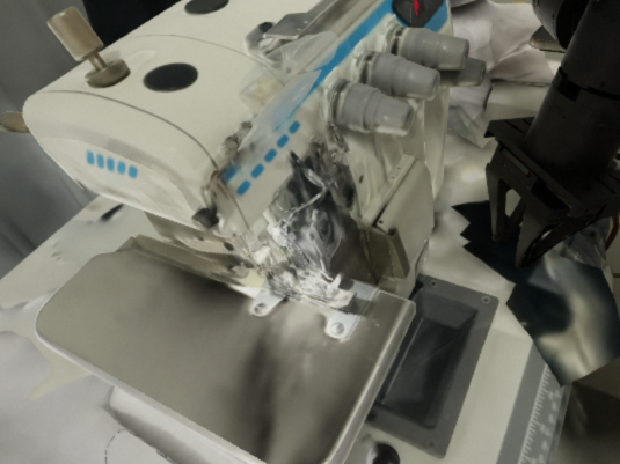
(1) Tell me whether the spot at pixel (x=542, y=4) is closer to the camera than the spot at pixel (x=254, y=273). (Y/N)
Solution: N
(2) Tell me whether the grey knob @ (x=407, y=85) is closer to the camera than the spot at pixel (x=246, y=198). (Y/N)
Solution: N
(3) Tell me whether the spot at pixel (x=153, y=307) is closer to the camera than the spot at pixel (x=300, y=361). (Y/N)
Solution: N
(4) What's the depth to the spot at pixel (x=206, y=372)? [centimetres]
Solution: About 25.3 centimetres
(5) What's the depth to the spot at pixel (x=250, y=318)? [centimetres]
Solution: About 27.1 centimetres
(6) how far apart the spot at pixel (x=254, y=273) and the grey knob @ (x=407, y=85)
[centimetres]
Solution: About 13.5 centimetres
